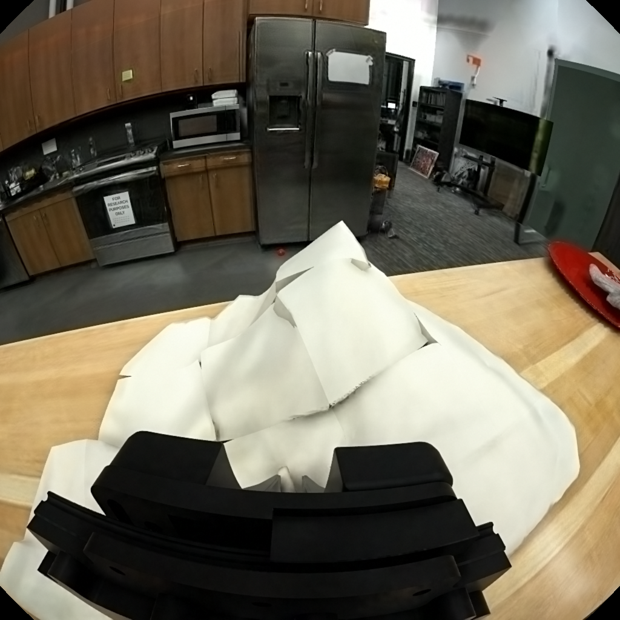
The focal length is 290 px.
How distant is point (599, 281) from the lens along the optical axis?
31.9 cm

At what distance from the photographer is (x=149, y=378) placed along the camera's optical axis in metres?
0.201

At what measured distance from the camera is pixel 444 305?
0.291 meters

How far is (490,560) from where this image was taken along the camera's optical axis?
0.025 metres

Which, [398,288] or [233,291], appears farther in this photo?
[233,291]

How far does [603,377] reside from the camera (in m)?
0.205

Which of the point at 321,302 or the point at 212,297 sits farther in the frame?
the point at 212,297

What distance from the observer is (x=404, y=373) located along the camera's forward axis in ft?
0.538

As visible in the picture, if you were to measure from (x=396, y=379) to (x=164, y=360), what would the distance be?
182 millimetres

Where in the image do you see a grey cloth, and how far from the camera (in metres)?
(594, 274), 0.329 metres

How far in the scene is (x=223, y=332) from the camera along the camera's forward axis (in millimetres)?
235

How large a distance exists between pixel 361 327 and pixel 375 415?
0.172 feet

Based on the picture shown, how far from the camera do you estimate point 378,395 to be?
0.161 metres

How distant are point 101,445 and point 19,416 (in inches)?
6.27

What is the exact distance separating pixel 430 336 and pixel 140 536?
7.36 inches

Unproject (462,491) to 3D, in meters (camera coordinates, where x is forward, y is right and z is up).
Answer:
(0.120, 0.085, -0.101)

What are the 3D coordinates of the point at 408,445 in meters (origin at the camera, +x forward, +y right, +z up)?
(0.047, 0.018, -0.025)

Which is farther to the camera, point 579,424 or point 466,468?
point 579,424
